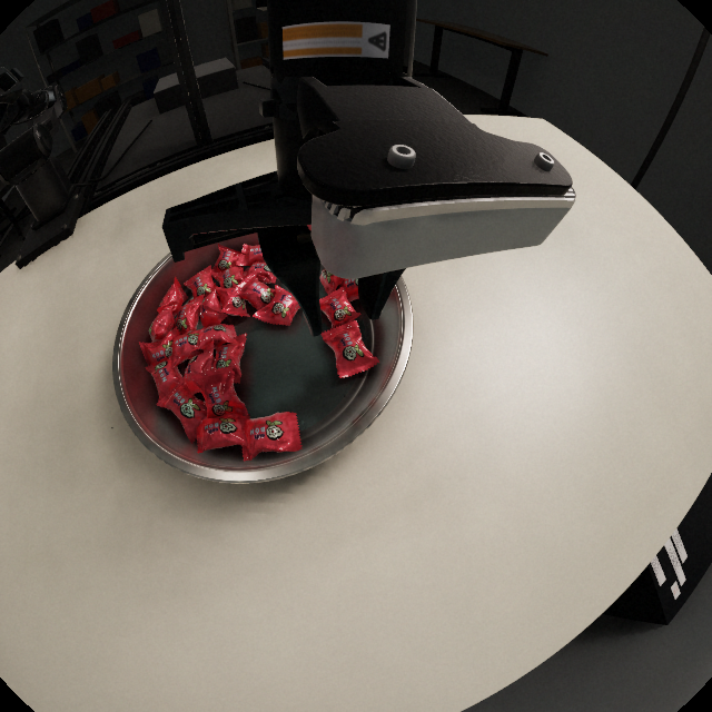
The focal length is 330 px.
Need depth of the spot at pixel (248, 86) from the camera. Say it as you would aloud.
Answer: six hundred sixty-two millimetres
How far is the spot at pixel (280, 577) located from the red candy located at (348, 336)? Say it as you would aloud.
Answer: one hundred seventy-four millimetres
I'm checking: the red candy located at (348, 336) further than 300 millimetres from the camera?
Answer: nope
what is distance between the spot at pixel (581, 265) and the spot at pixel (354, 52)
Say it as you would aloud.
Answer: three hundred forty-seven millimetres
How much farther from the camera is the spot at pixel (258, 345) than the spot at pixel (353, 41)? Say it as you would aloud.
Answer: one hundred eighty millimetres
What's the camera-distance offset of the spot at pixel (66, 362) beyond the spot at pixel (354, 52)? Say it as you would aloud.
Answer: one hundred seventy millimetres
